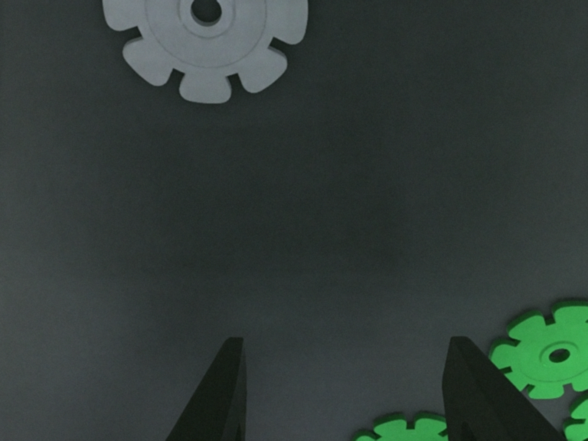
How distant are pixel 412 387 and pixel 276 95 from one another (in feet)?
0.287

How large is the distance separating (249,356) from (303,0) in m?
0.086

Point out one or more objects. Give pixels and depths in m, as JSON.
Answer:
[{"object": "white snowflake block", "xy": [254, 63], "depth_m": 0.110}]

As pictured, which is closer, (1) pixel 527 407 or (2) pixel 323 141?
(1) pixel 527 407

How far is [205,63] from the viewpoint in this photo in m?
0.110

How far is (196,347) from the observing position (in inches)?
6.08

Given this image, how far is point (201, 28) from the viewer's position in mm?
106

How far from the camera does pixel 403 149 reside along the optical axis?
12.4 cm

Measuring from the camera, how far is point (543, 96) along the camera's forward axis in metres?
0.118

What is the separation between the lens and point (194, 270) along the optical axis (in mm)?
140

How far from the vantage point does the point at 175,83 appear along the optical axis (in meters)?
0.114

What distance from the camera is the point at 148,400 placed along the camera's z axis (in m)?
0.166

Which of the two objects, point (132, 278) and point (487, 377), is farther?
point (132, 278)

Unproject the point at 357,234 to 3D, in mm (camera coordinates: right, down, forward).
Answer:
(13, 3, 135)

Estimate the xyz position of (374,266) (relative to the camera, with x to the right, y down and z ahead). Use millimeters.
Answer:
(17, 10, 141)

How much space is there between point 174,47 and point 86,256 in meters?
0.052

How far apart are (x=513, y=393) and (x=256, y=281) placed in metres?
0.061
